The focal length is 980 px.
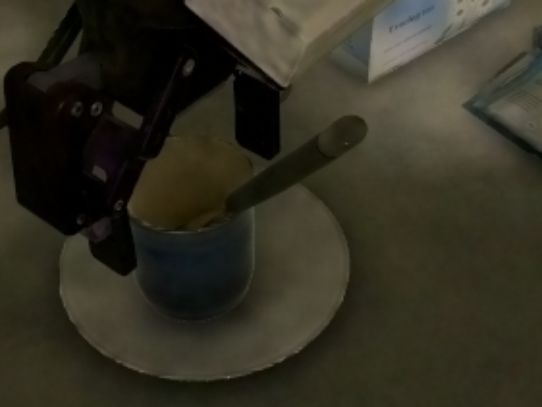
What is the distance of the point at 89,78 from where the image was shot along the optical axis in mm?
337

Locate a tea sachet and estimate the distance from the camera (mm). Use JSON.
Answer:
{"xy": [471, 108], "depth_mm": 575}

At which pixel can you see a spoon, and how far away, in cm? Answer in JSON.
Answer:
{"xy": [249, 193], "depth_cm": 39.2}

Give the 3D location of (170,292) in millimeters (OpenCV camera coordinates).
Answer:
(-45, 40, 439)

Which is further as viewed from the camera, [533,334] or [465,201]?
[465,201]

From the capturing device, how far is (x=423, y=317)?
46.9cm

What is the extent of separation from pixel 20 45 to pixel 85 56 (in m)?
0.300

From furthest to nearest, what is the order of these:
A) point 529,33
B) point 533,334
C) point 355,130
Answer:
point 529,33, point 533,334, point 355,130

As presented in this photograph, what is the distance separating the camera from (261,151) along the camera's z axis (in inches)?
17.81

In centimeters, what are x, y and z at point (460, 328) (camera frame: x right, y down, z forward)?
(9.0, 5.9, 46.4)

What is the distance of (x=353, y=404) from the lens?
435mm

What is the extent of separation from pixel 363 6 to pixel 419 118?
31.7 cm

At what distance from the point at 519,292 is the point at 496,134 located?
0.116 m

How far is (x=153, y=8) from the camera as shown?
0.320 meters

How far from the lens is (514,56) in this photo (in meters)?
0.611

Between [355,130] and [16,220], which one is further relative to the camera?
[16,220]

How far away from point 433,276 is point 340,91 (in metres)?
0.150

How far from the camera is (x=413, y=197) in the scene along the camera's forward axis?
526mm

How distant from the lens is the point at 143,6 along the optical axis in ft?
1.049
